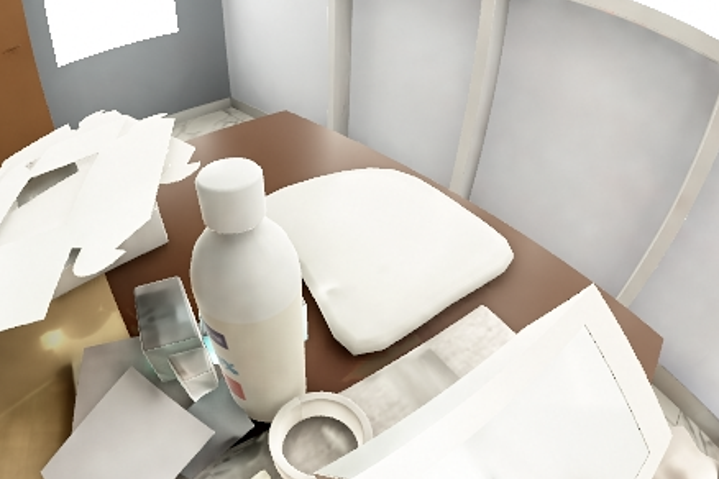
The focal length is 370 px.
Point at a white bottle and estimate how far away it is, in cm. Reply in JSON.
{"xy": [237, 309], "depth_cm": 15.4}
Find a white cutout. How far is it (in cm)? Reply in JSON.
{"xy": [130, 173], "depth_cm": 27.2}
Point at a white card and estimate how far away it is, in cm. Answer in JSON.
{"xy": [123, 458], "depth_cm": 19.8}
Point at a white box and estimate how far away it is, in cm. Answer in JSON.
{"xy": [512, 473], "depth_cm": 11.8}
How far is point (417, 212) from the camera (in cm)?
39.0
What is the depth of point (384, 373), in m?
0.266
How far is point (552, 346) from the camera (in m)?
0.148
